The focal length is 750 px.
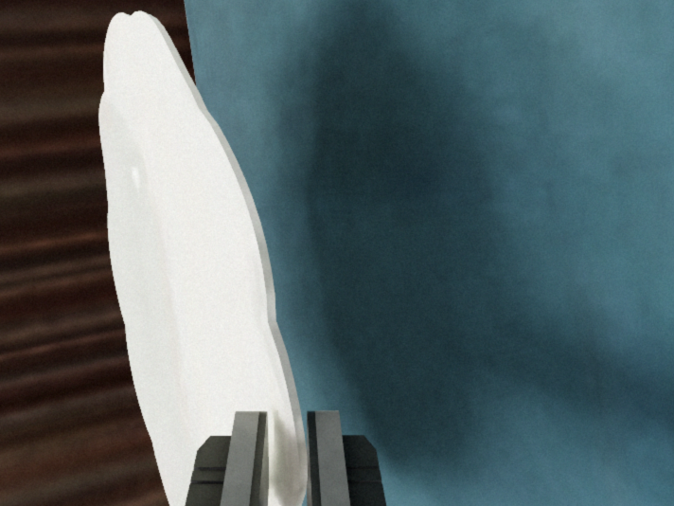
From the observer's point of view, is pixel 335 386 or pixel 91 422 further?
pixel 91 422

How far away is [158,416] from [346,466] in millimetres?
138

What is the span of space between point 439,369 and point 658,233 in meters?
0.096

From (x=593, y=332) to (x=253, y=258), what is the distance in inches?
3.44

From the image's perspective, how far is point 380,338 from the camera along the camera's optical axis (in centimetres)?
27.3

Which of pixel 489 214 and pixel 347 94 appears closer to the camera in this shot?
pixel 489 214

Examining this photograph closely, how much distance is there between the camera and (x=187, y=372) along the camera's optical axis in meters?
0.235

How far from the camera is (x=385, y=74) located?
24.2 centimetres

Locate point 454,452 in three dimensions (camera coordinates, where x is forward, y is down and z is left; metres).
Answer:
(0.243, 0.064, -0.038)

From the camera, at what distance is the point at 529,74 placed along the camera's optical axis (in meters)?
0.188

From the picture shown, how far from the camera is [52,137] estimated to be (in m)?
0.418

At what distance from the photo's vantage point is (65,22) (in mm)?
406

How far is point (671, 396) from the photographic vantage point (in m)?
0.168

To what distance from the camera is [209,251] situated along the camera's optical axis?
0.194 metres

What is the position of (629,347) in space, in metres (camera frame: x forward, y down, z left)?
(0.176, 0.021, -0.067)

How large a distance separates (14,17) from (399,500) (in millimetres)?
312

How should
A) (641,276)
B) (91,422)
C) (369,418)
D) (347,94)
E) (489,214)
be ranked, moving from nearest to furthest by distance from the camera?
(641,276) < (489,214) < (347,94) < (369,418) < (91,422)

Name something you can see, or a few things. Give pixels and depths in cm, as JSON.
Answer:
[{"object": "white cloud shaped plate", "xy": [157, 151], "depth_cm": 22.0}]
